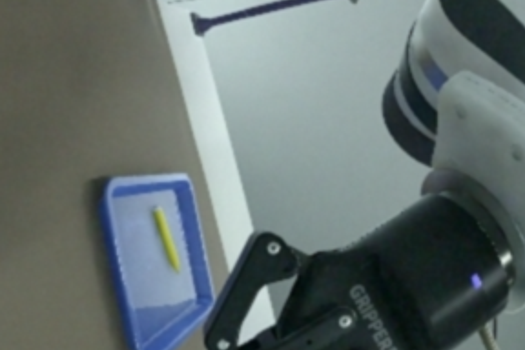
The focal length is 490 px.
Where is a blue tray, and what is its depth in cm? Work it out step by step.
Position in the image: (166, 301)
Endpoints: (140, 175), (175, 348)
Size in the image = sqrt((175 - 140)^2 + (348 - 175)^2) = 177 px
True size: about 26.3 cm
Depth = focal length * true size / size in the image = 490 * 26.3 / 177 = 72.8 cm
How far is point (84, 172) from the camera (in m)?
0.62
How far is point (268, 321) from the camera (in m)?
1.43
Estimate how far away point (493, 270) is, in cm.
18.2
